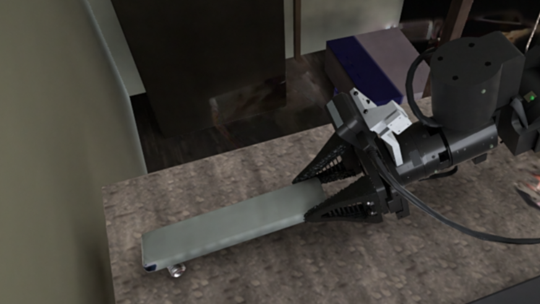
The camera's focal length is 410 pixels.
1. how long the long pale gray tray near (245, 227) in real life
I need it in cm. A rough figure will do.
20 cm
2. Please report the distance between the lens and the long pale gray tray near (245, 227). I need it in cm. A rough figure will do.
42 cm
